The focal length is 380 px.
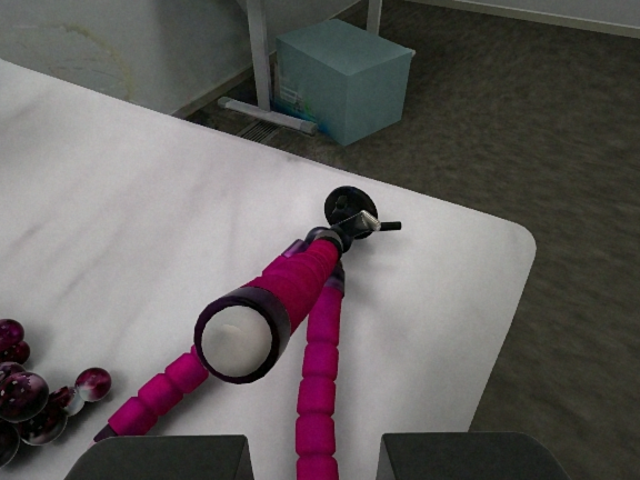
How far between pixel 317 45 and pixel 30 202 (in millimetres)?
1471

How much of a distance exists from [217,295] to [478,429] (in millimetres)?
831

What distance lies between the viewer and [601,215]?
4.150 feet

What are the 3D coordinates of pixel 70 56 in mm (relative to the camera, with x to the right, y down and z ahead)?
(-805, -593, 1203)

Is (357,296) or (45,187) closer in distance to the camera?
(357,296)

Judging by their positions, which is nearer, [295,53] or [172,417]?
[172,417]

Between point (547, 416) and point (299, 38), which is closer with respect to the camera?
point (547, 416)

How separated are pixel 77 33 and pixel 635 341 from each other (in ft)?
6.000

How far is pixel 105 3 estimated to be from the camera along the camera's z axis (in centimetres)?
123.1

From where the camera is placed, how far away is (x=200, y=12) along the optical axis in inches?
61.32

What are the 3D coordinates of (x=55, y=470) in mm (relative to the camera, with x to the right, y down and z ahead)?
(-108, 94, 152)

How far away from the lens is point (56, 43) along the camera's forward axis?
45.46 inches

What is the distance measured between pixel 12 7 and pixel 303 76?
934 mm

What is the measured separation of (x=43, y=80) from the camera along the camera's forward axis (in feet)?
1.268

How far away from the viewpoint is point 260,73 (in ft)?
5.043

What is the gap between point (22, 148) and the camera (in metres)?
0.305

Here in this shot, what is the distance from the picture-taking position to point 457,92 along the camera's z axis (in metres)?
1.826

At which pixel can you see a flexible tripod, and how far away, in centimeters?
(239, 343), 5.8 centimeters
